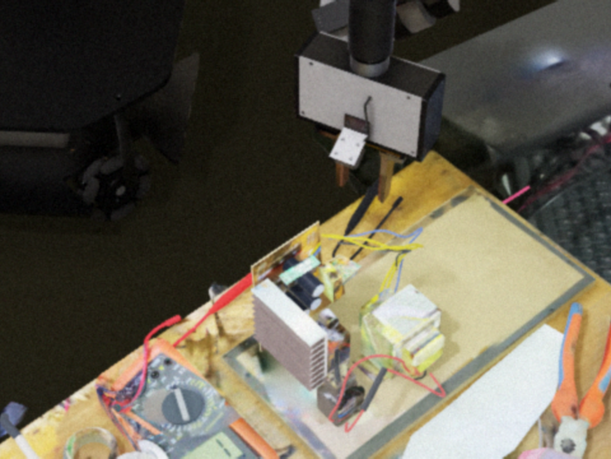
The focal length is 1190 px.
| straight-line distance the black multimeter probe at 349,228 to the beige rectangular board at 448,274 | 0.4 feet |
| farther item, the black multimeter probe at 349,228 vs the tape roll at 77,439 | the black multimeter probe |
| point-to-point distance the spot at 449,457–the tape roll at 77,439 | 1.2 feet |
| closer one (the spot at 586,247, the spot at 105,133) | the spot at 586,247 |
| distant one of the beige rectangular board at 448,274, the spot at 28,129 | the spot at 28,129 |
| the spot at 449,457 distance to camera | 3.7 feet |
